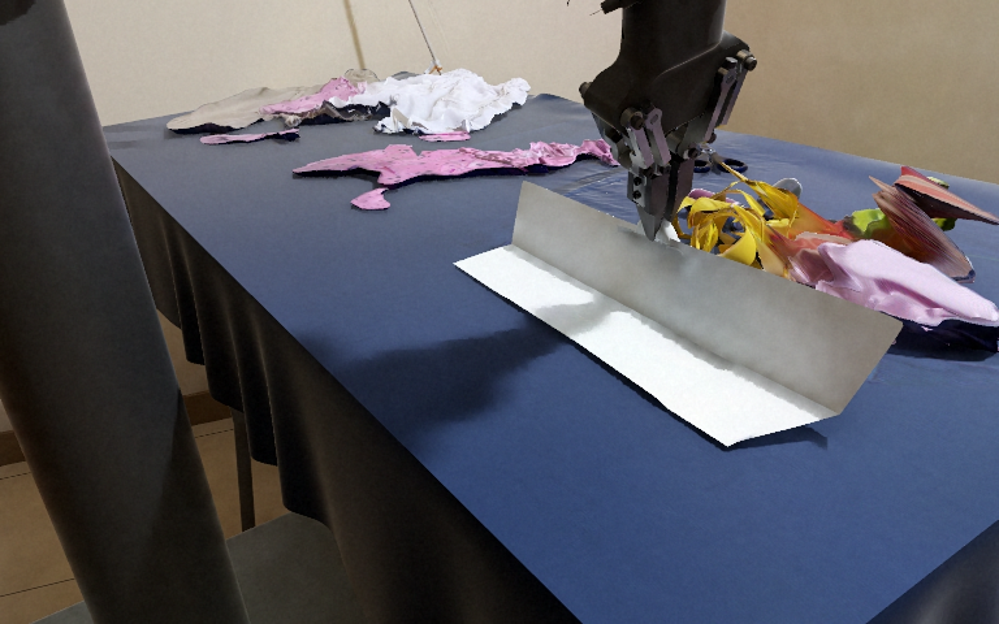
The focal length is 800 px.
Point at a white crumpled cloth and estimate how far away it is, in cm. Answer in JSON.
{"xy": [423, 104], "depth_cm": 112.1}
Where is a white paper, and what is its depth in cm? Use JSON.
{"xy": [738, 365], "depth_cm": 42.7}
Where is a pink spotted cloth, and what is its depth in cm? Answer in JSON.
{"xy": [412, 167], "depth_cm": 84.5}
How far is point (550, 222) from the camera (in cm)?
58.1
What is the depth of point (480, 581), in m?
0.360
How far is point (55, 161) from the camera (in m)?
0.551
